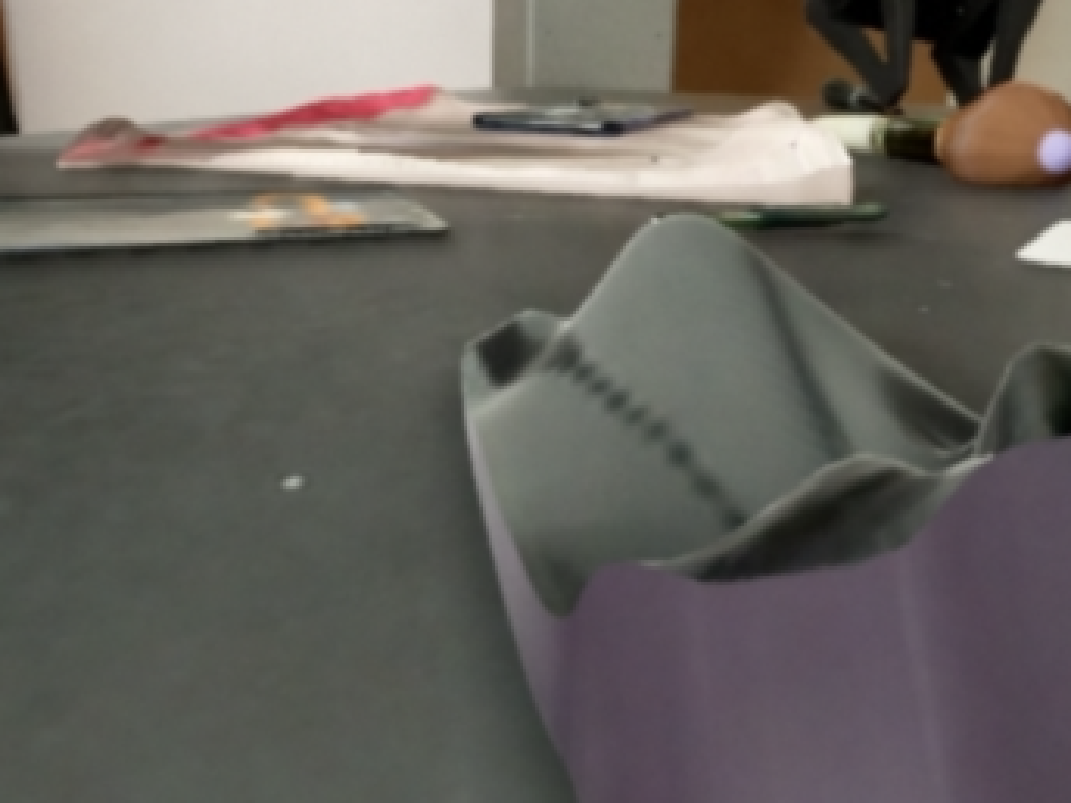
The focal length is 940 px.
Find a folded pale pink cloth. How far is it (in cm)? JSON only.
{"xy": [789, 154], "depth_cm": 28.5}
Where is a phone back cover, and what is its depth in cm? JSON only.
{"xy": [387, 206], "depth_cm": 25.1}
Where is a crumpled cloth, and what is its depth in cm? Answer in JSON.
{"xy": [1025, 795], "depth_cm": 3.9}
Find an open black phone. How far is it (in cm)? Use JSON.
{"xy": [509, 119], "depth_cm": 43.9}
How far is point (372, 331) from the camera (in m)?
0.149
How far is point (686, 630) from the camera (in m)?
0.047
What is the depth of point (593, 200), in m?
0.283
